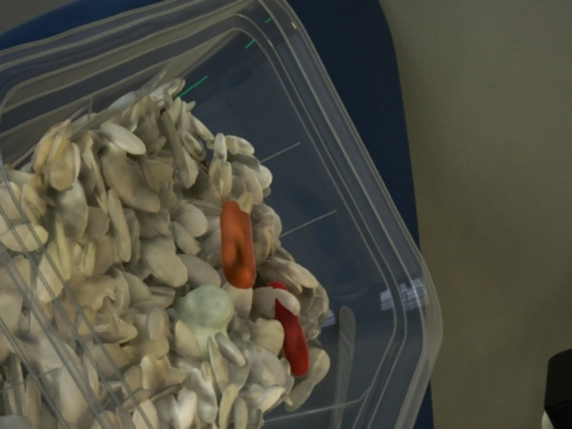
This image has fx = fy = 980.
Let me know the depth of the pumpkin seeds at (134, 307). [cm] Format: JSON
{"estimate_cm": 24.9}
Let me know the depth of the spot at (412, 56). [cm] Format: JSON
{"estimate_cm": 74.4}
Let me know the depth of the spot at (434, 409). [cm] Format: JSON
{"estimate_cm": 97.0}
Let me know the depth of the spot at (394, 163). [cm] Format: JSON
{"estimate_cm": 59.3}
